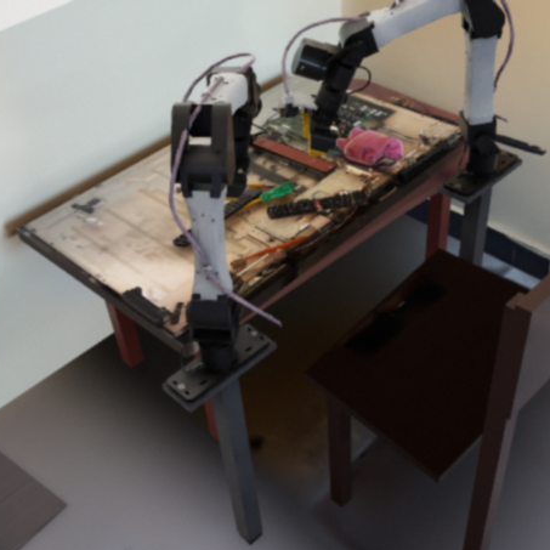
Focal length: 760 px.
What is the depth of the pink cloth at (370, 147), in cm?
194.2
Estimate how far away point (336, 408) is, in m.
1.57
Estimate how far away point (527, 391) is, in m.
1.18
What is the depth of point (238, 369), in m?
1.38
